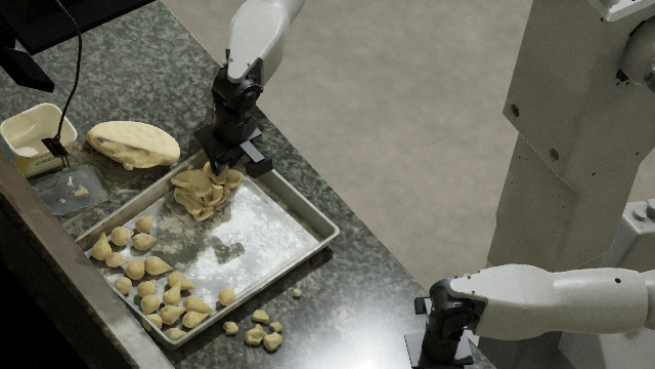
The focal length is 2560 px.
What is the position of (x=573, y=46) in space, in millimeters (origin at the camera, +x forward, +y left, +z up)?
(4428, -426, 238)

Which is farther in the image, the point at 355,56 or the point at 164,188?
the point at 355,56

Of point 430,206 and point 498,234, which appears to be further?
point 430,206

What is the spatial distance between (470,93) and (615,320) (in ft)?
7.182

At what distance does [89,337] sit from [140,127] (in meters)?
0.466

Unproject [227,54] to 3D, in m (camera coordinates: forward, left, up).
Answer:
(4.419, 0.172, 0.224)

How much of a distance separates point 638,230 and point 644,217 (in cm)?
3.7

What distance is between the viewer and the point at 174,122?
469.7 cm

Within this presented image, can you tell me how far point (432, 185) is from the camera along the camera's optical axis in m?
6.013

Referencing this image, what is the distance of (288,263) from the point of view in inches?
177.86

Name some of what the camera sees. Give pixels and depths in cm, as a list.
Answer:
- teardrop pastry (168, 319): 438.1 cm
- plastic tub lid (76, 177): 457.9 cm

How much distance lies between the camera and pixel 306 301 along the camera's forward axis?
4472 mm

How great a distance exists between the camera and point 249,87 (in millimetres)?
4379

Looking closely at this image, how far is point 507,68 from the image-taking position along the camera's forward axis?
6.287 meters

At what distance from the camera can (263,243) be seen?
14.895 feet

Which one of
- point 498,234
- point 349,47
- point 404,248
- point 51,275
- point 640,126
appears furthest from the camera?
point 349,47

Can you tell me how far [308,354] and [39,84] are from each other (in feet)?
2.246

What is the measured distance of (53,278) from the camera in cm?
434.6
